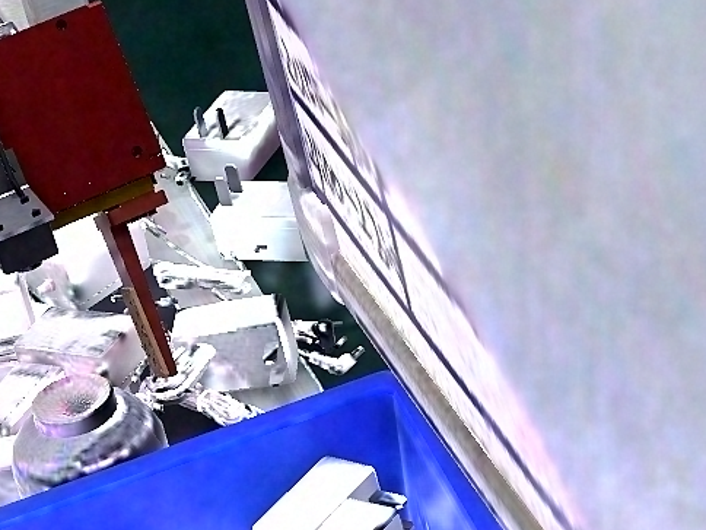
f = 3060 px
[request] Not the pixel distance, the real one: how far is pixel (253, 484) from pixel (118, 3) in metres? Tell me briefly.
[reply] The distance is about 0.64 meters.
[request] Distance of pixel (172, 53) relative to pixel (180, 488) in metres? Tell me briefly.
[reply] Close to 0.56 meters.
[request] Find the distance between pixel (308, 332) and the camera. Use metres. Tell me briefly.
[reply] 1.43 meters or so.
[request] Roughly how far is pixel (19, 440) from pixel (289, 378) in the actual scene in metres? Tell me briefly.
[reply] It's about 0.20 meters.
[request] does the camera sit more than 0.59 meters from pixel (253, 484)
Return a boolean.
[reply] True
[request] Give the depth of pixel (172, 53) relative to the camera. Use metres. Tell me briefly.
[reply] 1.74 meters.
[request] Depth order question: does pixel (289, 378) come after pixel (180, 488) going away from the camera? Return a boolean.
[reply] True
